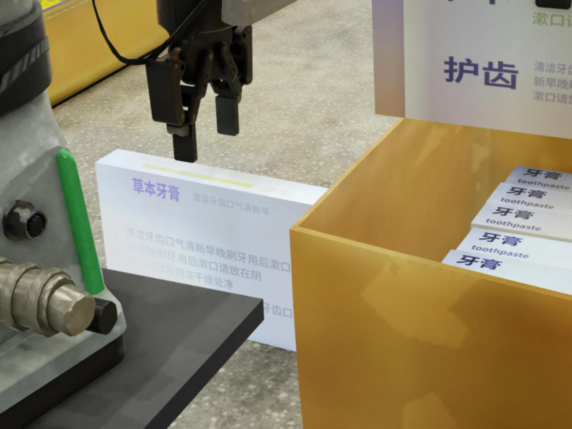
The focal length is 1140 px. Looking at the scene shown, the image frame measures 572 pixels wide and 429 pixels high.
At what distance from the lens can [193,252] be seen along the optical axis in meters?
1.110

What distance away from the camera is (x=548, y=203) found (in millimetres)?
1059

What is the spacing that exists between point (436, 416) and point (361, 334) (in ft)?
0.245

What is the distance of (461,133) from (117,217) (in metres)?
0.352

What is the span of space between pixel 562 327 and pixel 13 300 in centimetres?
35.4

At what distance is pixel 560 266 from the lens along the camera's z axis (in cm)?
95.3

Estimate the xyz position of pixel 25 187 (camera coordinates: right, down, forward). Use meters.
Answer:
(-0.110, -0.012, 0.480)

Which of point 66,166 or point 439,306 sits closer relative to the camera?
point 66,166

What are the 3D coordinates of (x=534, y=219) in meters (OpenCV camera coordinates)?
(0.225, 0.005, 1.029)

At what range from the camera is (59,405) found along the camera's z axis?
49.3 centimetres

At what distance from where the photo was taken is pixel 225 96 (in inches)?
42.71

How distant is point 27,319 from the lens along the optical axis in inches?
16.83

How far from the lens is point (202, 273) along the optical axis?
111.4 cm

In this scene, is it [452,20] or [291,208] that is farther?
[291,208]

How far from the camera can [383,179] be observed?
0.893m

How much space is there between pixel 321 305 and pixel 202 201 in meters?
0.341

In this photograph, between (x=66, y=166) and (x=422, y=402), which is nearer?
(x=66, y=166)
